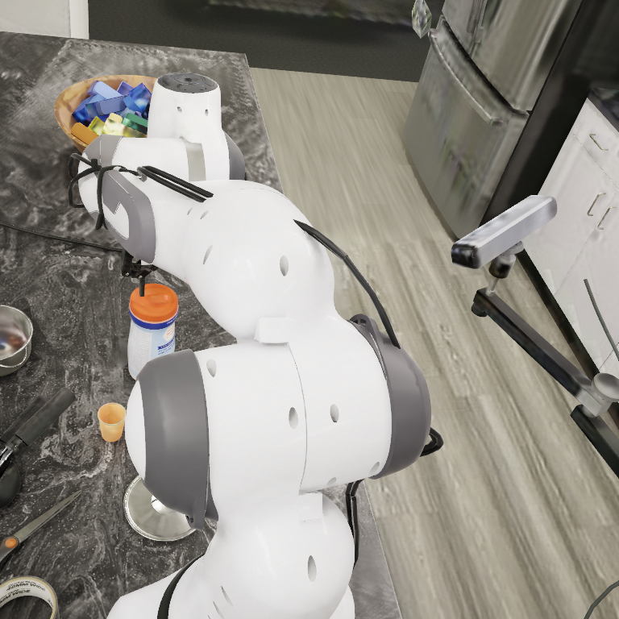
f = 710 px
Let me know the depth of the tape @ x=39, y=584. Reply in plain English. Along the camera's viewing axis, the tape @ x=39, y=584 is 87.9 centimeters out.
At what distance from the camera does the can opener @ x=30, y=427 appear? Reply in plain English. The can opener @ x=30, y=427 is at a depth of 100.6 centimeters.
Of the scissors @ x=10, y=546 and pixel x=63, y=312, is the latter farther from the camera? Yes or no? yes
